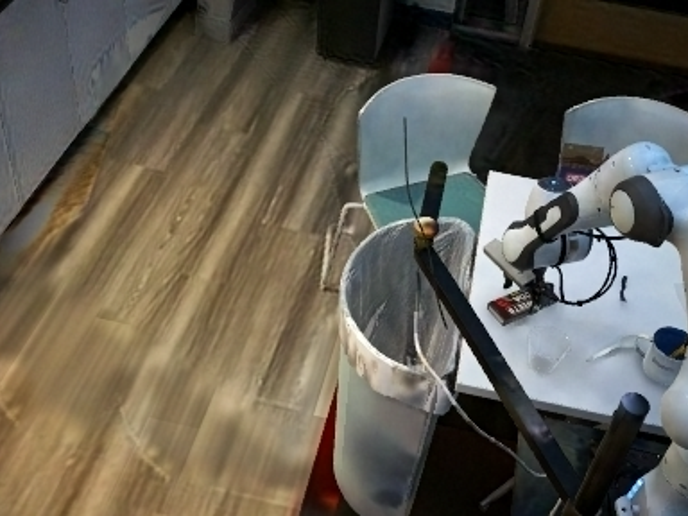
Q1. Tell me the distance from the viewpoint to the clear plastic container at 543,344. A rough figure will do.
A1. Around 195 centimetres.

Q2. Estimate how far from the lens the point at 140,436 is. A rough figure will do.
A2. Around 257 centimetres.

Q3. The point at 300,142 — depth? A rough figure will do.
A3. Around 364 centimetres.

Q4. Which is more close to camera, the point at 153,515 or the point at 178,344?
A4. The point at 153,515.

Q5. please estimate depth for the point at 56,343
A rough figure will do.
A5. Around 279 centimetres.

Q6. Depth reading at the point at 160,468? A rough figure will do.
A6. Around 250 centimetres.

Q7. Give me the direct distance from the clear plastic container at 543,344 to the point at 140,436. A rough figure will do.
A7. Around 123 centimetres.

